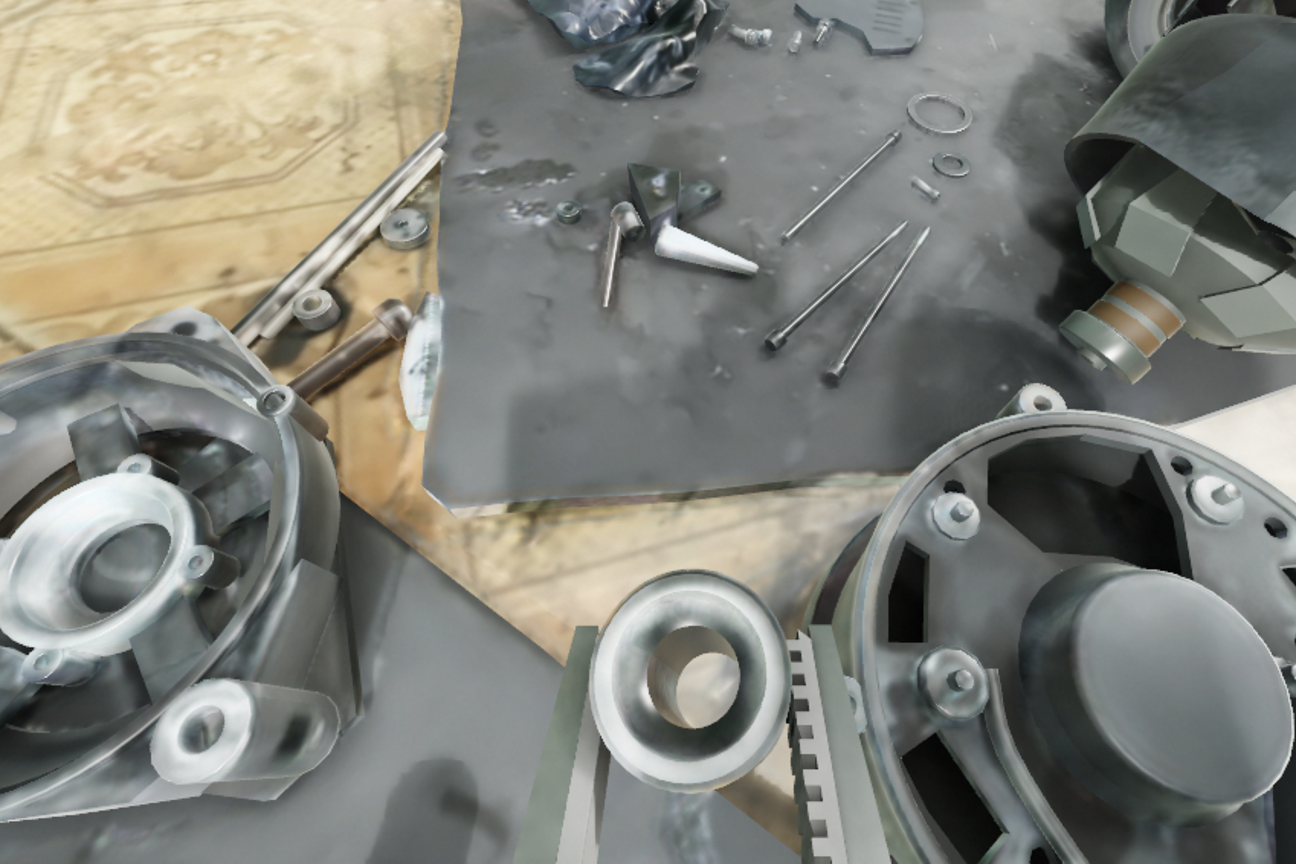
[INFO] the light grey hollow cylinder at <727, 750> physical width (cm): 2.6
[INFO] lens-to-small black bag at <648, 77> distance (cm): 35.8
